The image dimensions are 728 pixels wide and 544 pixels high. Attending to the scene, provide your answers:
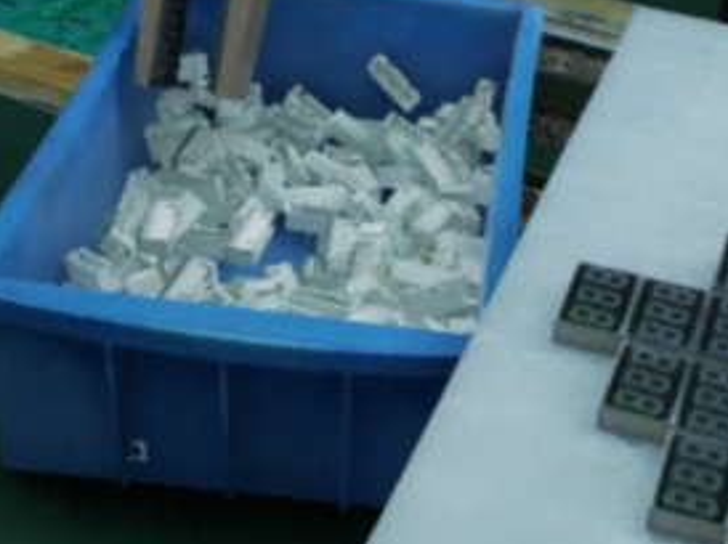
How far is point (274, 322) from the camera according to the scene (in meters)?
0.35

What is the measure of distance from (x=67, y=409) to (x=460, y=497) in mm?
134

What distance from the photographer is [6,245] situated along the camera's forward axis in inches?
14.82

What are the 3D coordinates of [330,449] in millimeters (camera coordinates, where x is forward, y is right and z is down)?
(379, -8, 44)

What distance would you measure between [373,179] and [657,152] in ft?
0.41

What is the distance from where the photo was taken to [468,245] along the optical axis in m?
0.44

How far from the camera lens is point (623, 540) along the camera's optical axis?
10.86 inches

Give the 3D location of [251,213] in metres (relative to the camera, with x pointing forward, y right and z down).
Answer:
(0.422, -0.031, -0.017)

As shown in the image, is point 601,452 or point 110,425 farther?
point 110,425

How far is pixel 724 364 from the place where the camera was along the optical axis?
30.8 cm

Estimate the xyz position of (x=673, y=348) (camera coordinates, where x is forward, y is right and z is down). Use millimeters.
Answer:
(313, 65, 17)

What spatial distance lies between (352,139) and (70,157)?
117mm

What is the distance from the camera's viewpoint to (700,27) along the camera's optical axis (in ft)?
1.50

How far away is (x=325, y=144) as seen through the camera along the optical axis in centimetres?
51.4

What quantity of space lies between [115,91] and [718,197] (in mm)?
186

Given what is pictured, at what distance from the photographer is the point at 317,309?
0.40 meters

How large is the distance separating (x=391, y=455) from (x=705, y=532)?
118 millimetres

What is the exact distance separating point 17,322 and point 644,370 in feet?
0.48

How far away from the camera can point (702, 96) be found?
1.376ft
